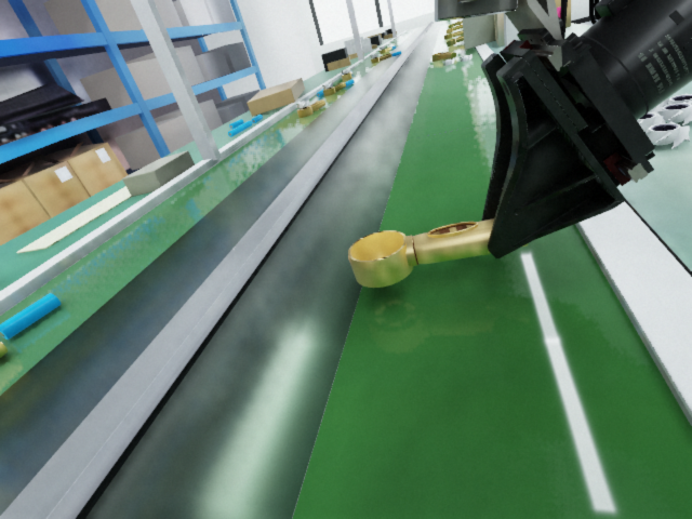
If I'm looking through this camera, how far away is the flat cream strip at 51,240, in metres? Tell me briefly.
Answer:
The flat cream strip at 51,240 is at a depth of 0.679 meters.
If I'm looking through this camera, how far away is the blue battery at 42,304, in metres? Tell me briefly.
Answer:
The blue battery at 42,304 is at a depth of 0.434 meters.
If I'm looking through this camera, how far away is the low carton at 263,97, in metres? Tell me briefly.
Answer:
The low carton at 263,97 is at a depth of 1.418 meters.
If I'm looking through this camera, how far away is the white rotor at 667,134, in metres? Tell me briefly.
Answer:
The white rotor at 667,134 is at a depth of 0.378 meters.
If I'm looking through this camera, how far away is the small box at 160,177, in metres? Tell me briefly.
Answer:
The small box at 160,177 is at a depth of 0.801 meters.
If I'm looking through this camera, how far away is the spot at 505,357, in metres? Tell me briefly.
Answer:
The spot at 505,357 is at a depth of 0.226 meters.
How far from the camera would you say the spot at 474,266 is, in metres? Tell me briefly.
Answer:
The distance between the lens and the spot at 474,266 is 0.310 meters.
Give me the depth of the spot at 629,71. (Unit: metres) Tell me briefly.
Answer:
The camera sees the spot at 629,71 at a depth of 0.188 meters.
